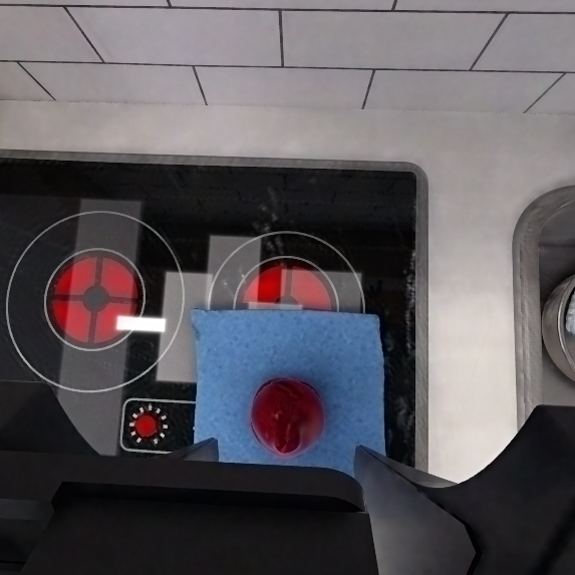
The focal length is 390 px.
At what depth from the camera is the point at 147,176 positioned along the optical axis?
0.238 metres

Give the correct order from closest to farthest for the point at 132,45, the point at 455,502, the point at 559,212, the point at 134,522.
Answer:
the point at 134,522, the point at 455,502, the point at 132,45, the point at 559,212

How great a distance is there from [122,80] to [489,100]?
21.8cm

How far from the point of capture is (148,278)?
0.230 metres

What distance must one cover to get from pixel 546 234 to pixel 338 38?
201 millimetres

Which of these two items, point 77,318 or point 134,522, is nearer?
point 134,522

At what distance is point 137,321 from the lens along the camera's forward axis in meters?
0.227

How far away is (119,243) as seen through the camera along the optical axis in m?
0.233

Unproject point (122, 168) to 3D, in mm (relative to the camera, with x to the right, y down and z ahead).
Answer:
(-103, -74, 239)

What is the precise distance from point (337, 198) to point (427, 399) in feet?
0.421

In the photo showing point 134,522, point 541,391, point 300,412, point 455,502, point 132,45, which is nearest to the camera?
point 134,522

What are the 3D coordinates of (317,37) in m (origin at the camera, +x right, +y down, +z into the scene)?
(0.014, -0.122, 0.189)

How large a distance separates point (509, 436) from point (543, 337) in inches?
3.77

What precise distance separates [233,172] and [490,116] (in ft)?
0.538

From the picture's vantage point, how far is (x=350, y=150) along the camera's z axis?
9.59 inches

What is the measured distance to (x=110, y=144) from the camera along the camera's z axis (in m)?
0.245

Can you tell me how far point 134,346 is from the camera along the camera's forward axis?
8.86 inches

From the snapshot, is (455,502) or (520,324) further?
(520,324)

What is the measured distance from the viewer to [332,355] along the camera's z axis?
0.719 feet

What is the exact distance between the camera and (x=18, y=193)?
0.237 meters

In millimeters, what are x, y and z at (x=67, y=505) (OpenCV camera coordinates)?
(-21, 20, 36)

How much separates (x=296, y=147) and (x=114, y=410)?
0.192 meters
